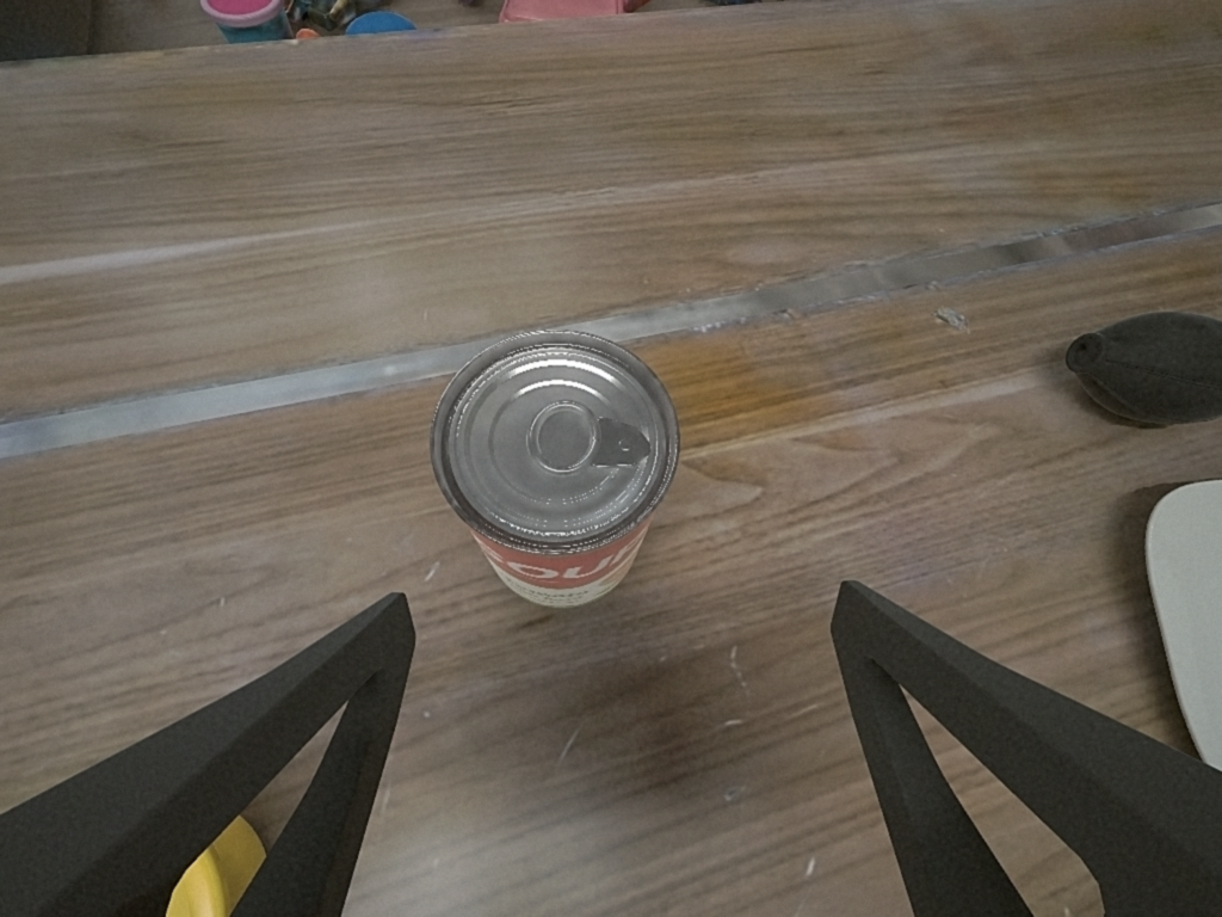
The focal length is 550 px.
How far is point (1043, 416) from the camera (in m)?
0.283
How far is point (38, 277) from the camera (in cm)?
27.8
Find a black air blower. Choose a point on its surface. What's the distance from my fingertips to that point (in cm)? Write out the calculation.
Where the fingertips would meet: pixel (621, 609), depth ≈ 11.5 cm
Black air blower: pixel (1186, 351), depth ≈ 24.1 cm
Ahead = object depth - fingertip depth = 24.1 - 11.5 = 12.6 cm
Right of the fingertips ≈ 25.1 cm
Down from the fingertips ≈ -7.9 cm
Total distance = √(ahead² + right² + down²) = √(12.6² + 25.1² + (-7.9)²) = 29.2 cm
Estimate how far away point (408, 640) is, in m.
0.114
